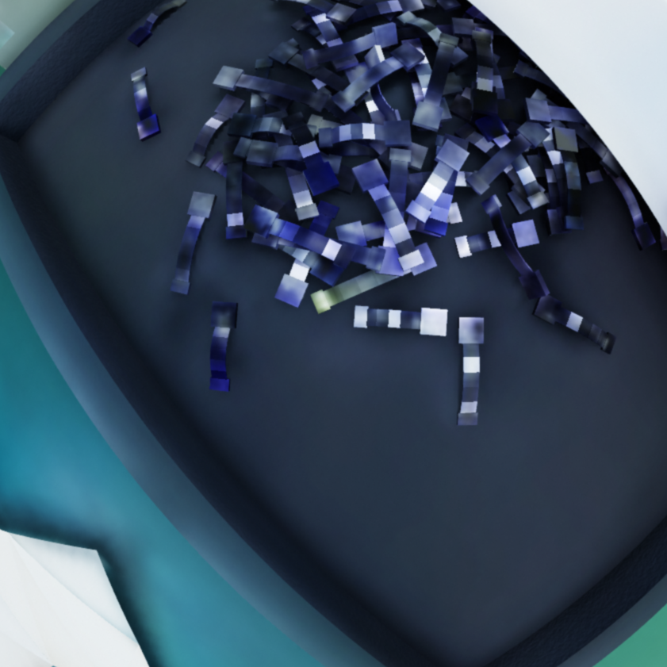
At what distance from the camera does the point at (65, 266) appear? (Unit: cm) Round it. 11 cm
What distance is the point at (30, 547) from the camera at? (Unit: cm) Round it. 12 cm
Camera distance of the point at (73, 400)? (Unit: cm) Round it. 14 cm
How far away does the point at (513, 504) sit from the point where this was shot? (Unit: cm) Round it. 11 cm
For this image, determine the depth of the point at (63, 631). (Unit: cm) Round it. 13 cm
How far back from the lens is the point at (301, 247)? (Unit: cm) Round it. 11 cm
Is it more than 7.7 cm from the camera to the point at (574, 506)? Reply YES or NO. YES
